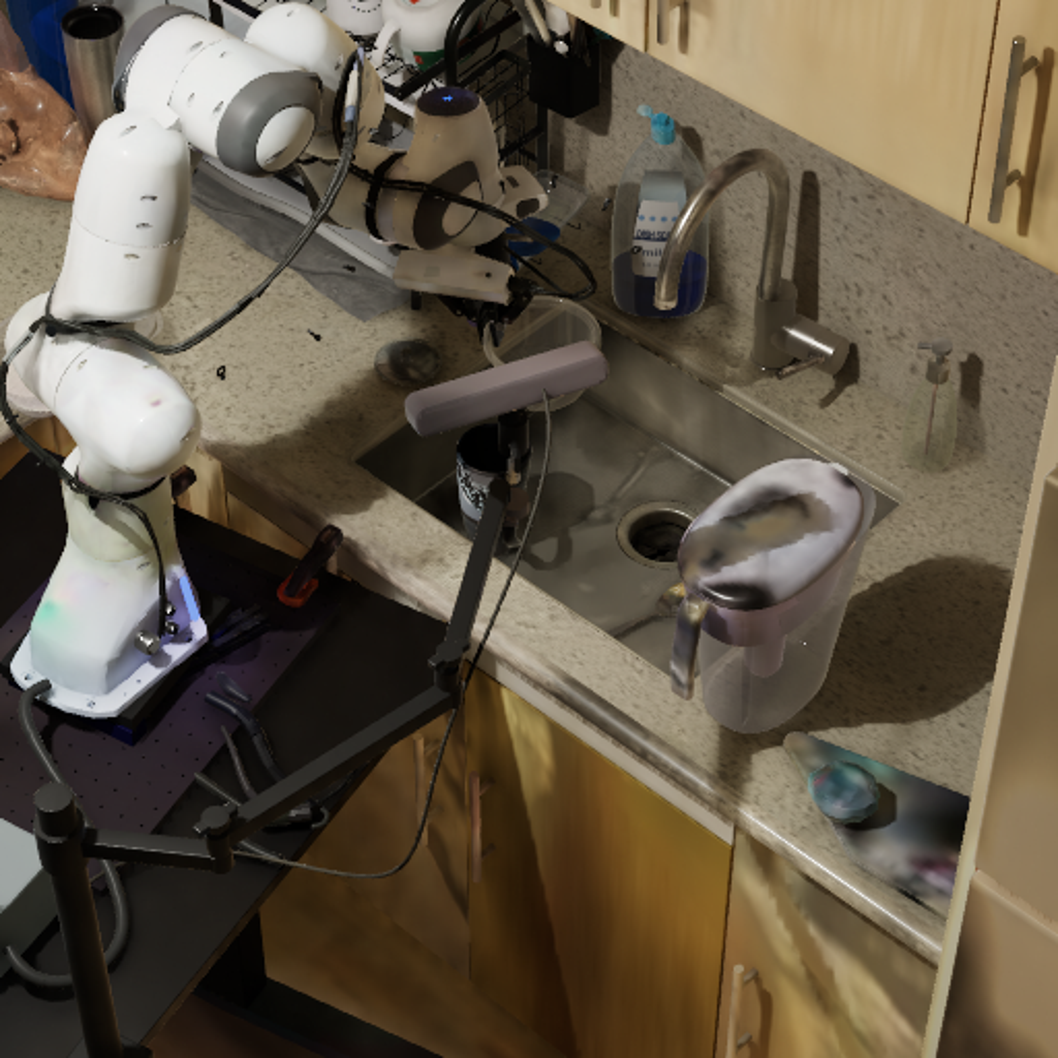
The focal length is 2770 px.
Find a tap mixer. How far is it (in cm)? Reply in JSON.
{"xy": [823, 354], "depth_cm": 327.3}
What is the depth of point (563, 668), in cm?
301.7
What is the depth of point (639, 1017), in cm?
334.2
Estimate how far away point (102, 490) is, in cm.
279.3
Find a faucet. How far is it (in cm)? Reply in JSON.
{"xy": [775, 261], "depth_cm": 323.0}
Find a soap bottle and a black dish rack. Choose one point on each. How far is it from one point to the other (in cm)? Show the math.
Soap bottle: pixel (935, 430), depth: about 317.1 cm
Black dish rack: pixel (556, 85), depth: about 331.1 cm
Gap across the image: about 60.0 cm
Depth gap = 331.1 - 317.1 = 14.0 cm
Total distance = sqrt(gap across the image^2 + depth gap^2) = sqrt(60.0^2 + 14.0^2) = 61.6 cm
